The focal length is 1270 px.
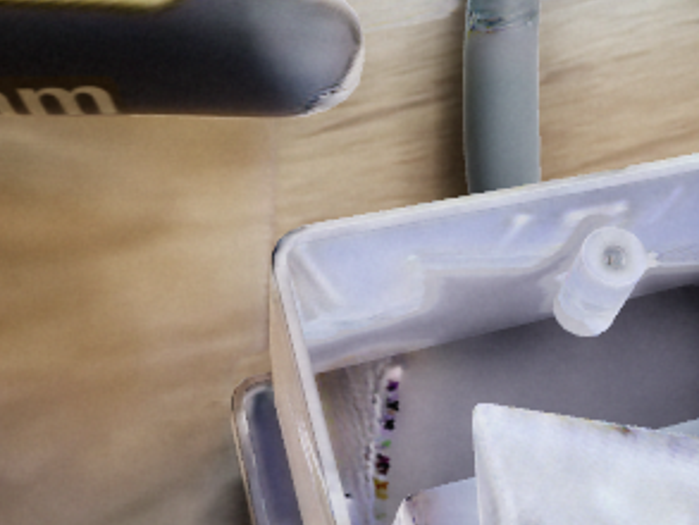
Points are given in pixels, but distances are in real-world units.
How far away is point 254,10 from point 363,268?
0.038 metres

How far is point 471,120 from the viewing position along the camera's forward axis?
7.15 inches

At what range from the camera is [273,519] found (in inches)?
6.25

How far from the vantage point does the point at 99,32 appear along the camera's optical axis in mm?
153

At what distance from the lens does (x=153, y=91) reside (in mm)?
160

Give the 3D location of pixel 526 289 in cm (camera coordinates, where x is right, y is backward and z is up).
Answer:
(2.1, -15.6, -0.3)

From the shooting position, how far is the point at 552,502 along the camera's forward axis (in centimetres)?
9.8

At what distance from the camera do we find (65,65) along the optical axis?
6.14 inches

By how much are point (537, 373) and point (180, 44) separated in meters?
0.062

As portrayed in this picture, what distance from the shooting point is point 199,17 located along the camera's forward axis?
152 millimetres

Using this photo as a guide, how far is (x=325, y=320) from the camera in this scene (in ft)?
0.480

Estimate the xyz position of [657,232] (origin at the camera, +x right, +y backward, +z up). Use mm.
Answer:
(34, -147, 3)

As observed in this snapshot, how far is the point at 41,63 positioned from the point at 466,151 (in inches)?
2.39

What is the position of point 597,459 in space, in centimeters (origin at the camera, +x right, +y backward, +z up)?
(2.0, -10.3, -1.6)

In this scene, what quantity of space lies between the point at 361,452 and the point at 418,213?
48mm

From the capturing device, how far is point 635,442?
106 millimetres
